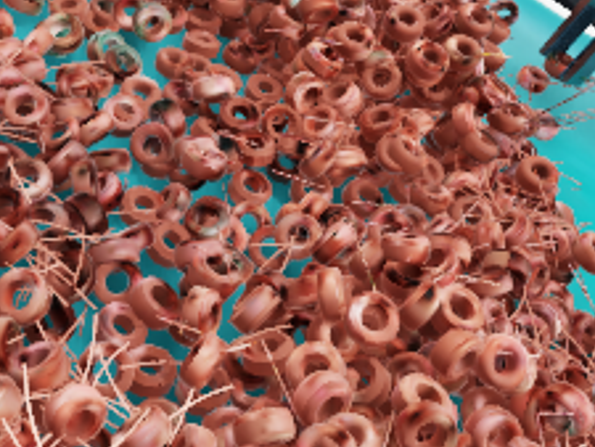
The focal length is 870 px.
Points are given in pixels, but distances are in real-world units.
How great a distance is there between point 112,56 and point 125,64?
0.79 inches

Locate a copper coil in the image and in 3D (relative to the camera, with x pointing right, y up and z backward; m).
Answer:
(413, 279), at (0.059, -0.028, -0.467)

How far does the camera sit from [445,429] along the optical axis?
1.303 ft

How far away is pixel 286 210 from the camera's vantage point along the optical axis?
0.519 meters

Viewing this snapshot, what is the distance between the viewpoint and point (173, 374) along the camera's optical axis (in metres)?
0.414

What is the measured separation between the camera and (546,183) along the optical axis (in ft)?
1.901

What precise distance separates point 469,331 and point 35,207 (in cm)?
22.4

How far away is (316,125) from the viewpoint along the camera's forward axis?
55.2cm

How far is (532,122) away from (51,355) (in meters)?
0.423

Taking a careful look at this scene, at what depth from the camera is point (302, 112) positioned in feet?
1.805

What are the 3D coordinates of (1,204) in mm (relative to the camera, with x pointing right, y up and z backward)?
(-150, 9, -423)

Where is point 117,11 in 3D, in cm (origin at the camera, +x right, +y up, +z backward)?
(-12.2, 14.3, -56.5)

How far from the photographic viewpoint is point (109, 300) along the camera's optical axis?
431 millimetres

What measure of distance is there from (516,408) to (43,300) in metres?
0.244

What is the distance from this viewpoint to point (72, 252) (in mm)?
421
